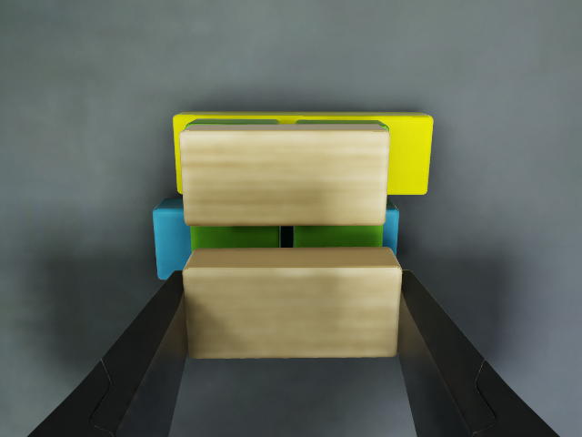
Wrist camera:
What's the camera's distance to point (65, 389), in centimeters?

20.8

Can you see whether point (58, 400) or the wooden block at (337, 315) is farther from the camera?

point (58, 400)

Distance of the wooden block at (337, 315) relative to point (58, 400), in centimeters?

14.6

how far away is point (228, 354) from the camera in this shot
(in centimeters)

13.2

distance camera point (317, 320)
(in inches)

5.1

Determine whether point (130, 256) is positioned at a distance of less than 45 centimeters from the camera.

yep

